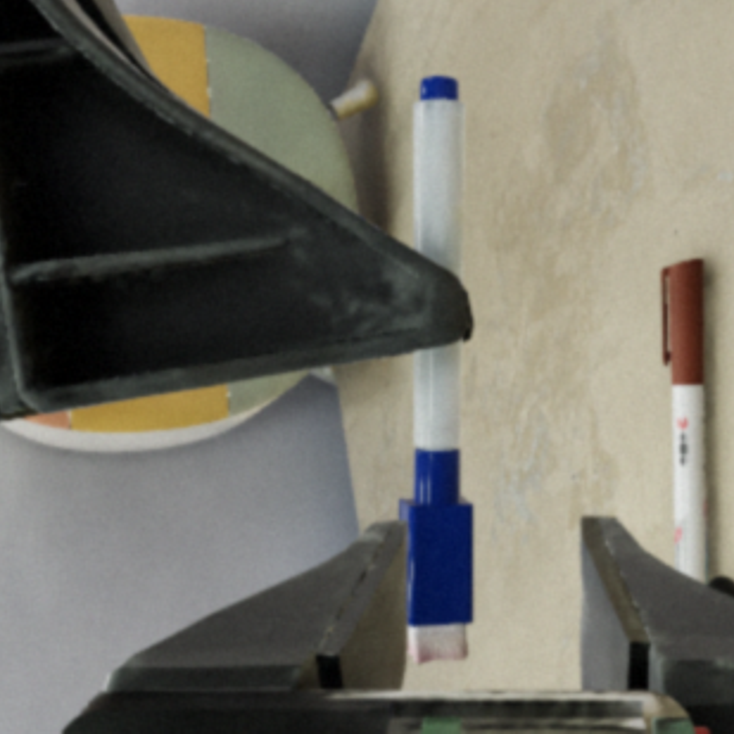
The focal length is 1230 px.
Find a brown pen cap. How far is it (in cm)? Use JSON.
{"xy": [685, 293], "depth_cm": 40.0}
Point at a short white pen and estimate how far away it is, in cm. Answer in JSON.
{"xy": [440, 103], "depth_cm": 23.3}
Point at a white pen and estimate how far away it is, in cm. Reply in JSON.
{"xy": [692, 559], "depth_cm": 39.4}
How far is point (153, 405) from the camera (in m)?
0.638
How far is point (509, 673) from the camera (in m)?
0.542
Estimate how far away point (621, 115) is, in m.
0.462
